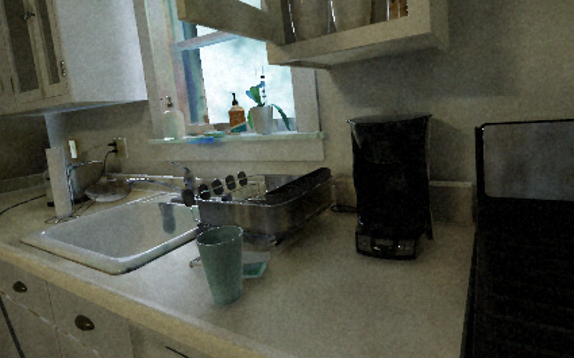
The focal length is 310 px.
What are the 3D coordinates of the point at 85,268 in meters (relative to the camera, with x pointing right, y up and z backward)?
(-0.512, -0.213, -0.877)

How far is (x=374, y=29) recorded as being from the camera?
0.579 m

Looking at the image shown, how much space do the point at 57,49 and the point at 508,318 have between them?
1.694 metres

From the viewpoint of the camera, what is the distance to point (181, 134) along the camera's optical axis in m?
1.480

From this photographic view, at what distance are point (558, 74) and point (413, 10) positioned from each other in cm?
44.0

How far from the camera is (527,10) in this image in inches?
26.42

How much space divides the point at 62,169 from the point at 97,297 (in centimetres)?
79.7

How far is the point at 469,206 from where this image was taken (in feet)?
2.695

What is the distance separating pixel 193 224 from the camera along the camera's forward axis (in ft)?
4.187

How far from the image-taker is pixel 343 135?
1.028m

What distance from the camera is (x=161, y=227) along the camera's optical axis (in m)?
1.398

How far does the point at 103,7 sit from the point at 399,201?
1.489m

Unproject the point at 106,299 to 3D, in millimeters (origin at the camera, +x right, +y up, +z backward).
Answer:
(-384, -244, -738)

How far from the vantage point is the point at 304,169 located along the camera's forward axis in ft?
3.777

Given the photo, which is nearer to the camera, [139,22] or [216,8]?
[216,8]

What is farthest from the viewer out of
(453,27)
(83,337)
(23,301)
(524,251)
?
(23,301)

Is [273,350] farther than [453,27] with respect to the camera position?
No
